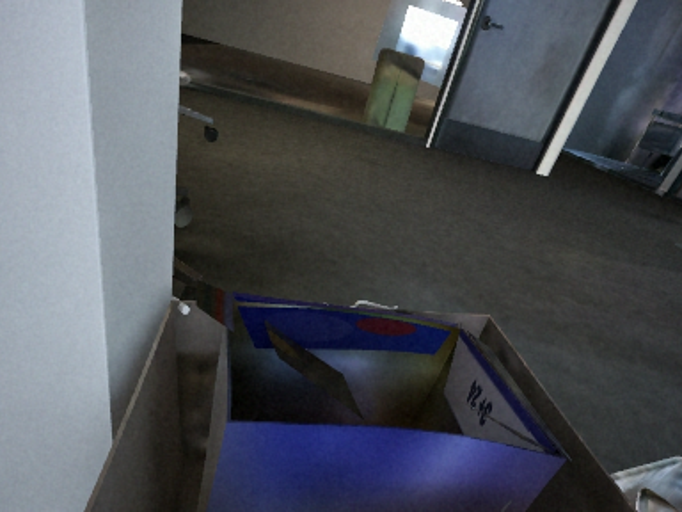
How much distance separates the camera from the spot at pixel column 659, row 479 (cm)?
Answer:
roughly 46.0 centimeters
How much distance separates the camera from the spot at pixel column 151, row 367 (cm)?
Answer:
roughly 29.8 centimeters
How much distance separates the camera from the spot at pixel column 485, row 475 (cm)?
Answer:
roughly 27.5 centimeters
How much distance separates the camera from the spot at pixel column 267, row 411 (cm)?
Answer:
roughly 44.6 centimeters
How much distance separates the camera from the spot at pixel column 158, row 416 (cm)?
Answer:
roughly 33.2 centimeters
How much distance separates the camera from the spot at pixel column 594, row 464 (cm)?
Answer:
roughly 29.7 centimeters
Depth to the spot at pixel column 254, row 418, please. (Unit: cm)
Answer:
roughly 44.9 centimeters
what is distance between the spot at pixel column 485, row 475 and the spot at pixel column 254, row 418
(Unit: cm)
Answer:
roughly 27.5 centimeters
